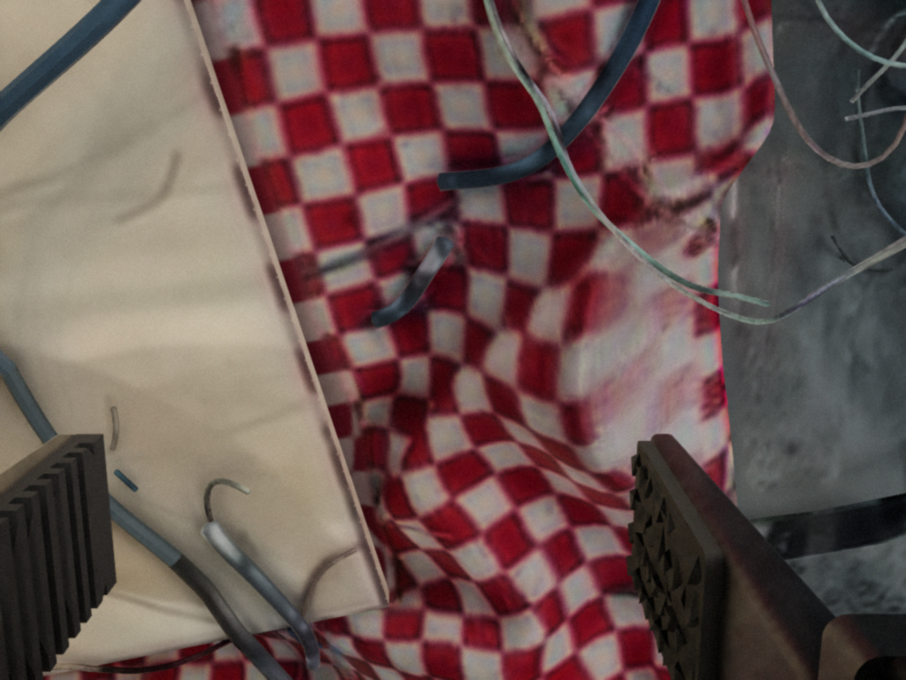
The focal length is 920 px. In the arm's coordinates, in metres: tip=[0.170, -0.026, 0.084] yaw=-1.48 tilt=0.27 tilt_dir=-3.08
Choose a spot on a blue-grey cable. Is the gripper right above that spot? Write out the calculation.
Blue-grey cable: at (49, 67)
Spot straight below the gripper: (409, 202)
Offset right in the picture ≈ -0.060 m
Offset up in the picture ≈ 0.053 m
Picture right, in the arm's axes = (cos(yaw), sin(yaw)) = (cos(-1.48), sin(-1.48)) = (0.091, -0.996)
Picture up, in the arm's axes = (-sin(yaw), cos(yaw)) = (0.996, 0.091)
Move = offset right * picture right + offset up * picture up = -0.060 * (0.091, -0.996) + 0.053 * (0.996, 0.091) = (0.047, 0.065) m
Goal = tip + move = (0.170, -0.026) + (0.047, 0.065) = (0.217, 0.039) m
Distance to move = sqrt(0.047^2 + 0.065^2) = 0.080 m
Lined up (within 0.02 m)? 0.080 >= 0.02, so no
